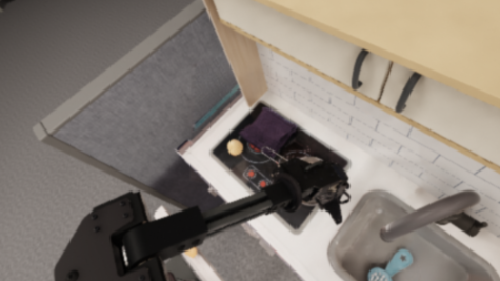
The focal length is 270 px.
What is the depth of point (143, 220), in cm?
24.2
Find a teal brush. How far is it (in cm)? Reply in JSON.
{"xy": [380, 277], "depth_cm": 51.3}
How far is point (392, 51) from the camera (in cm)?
19.7
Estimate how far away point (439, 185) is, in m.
0.488
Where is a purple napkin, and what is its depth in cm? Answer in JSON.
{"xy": [274, 132], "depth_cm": 64.1}
